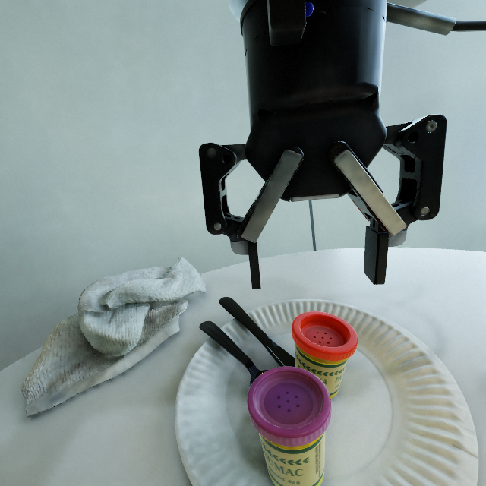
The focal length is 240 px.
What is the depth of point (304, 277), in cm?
40.9
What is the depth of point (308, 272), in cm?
42.2
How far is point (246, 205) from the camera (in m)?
0.732
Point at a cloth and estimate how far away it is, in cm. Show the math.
Pixel: (112, 314)
Endpoints: (79, 299), (129, 367)
Size in pixels = sqrt((129 - 79)^2 + (367 - 299)^2) = 84 px
Physical size: about 10.4 cm
Distance = focal length * physical size / size in pixels = 240 * 10.4 / 84 = 29.7 cm
